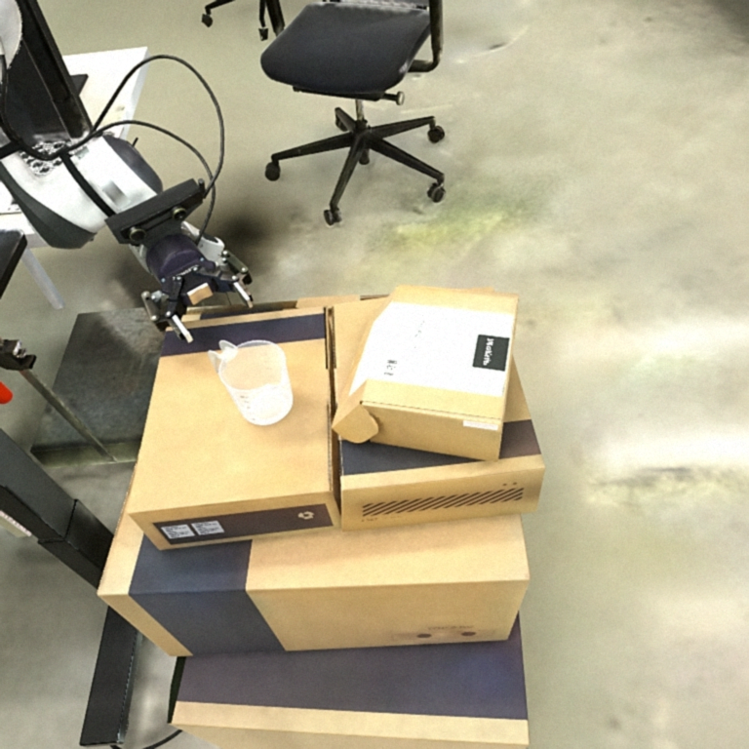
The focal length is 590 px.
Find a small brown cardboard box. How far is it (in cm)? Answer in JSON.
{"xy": [448, 341], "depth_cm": 70.4}
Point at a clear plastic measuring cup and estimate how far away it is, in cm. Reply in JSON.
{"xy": [266, 380], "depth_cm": 78.6}
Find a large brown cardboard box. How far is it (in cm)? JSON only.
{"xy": [178, 606], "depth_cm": 77.3}
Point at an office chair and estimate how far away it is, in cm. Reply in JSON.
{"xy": [315, 59], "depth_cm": 185.0}
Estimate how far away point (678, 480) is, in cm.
143.7
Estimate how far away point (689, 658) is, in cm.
119.2
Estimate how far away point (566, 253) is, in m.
1.978
